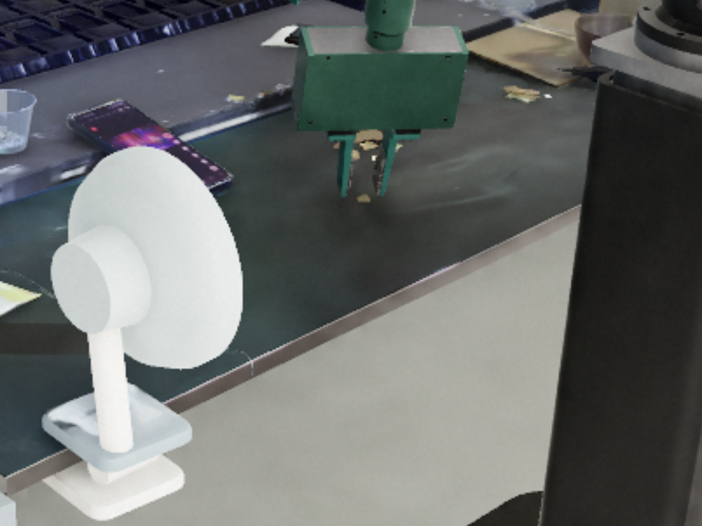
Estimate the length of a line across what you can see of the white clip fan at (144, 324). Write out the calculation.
Real size ≈ 26.6 cm
Endpoints: (134, 508), (154, 148)
Size in pixels = √((154 - 134)² + (508 - 148)²) = 361 px
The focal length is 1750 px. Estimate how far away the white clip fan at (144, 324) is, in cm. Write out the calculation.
Depth = focal length · real size / size in pixels = 1750 · 26.6 / 361 = 128.9 cm
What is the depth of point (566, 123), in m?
1.929
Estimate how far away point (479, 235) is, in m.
1.660
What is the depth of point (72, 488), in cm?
128.8
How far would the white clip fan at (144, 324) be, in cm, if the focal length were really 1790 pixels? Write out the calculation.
Depth = focal length · real size / size in pixels = 1790 · 26.6 / 361 = 131.9 cm
